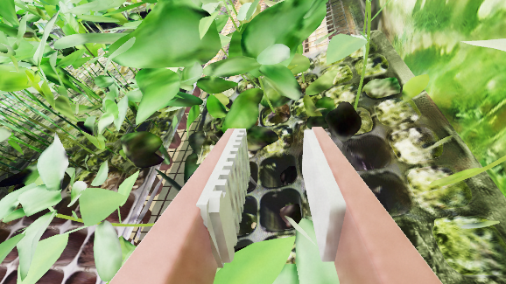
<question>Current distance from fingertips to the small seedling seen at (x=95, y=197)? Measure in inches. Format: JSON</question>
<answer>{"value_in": 4.0}</answer>
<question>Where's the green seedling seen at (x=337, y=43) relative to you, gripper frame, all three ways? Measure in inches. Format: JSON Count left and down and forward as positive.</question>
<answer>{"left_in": -1.4, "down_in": -1.5, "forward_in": 2.3}</answer>
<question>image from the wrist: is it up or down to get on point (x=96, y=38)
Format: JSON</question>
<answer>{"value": "up"}</answer>
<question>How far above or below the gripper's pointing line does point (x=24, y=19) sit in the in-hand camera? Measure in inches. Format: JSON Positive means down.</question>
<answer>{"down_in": -2.2}</answer>
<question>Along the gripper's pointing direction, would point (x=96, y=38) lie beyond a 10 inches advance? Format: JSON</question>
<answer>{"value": false}</answer>
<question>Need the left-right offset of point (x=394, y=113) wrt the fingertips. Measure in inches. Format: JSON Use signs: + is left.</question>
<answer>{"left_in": -4.7}</answer>
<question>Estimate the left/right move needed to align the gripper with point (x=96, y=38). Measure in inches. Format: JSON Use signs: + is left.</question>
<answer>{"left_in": 7.1}</answer>
